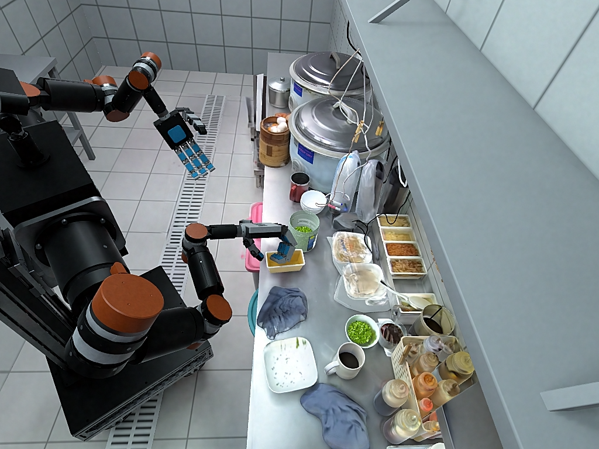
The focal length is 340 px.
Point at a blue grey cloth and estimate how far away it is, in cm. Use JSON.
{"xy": [286, 313], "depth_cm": 112.7}
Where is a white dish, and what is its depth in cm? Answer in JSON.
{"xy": [286, 373], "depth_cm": 102.7}
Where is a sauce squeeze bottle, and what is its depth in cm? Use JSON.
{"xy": [392, 429], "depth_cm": 87.8}
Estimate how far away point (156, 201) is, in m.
2.527
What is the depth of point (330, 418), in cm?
93.4
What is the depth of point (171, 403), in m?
1.662
